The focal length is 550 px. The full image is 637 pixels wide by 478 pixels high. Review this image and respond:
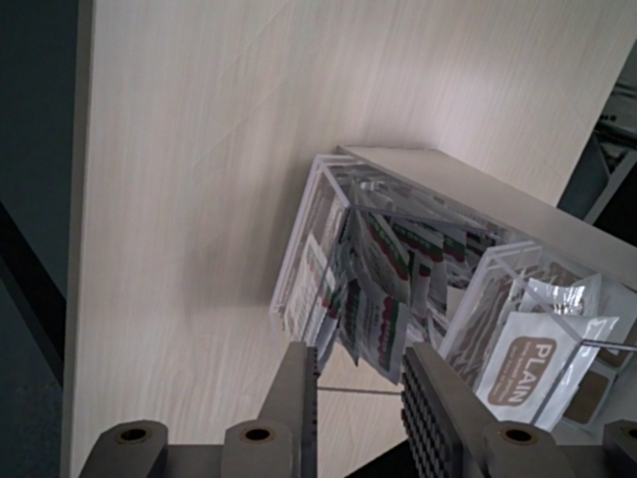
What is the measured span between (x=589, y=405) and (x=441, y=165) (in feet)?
0.627

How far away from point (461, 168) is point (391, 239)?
144mm

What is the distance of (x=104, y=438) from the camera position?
88 mm

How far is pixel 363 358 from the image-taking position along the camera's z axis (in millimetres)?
368

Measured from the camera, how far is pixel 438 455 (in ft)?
0.352

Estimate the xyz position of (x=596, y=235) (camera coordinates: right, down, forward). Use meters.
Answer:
(0.181, -0.002, 0.355)

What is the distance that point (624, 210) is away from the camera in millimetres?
1510

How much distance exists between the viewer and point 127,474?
7.8 cm

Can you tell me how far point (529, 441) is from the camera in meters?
0.087

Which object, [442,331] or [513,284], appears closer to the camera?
[513,284]

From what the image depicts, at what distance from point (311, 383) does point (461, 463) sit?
0.038 metres

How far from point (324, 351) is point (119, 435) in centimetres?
24.7

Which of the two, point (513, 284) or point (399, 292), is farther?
point (399, 292)

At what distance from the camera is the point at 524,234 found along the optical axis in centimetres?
31.5

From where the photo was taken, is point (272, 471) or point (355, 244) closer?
point (272, 471)

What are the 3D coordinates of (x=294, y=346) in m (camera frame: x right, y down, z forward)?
(-0.007, 0.029, 0.147)

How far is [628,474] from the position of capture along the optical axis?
8.3 centimetres
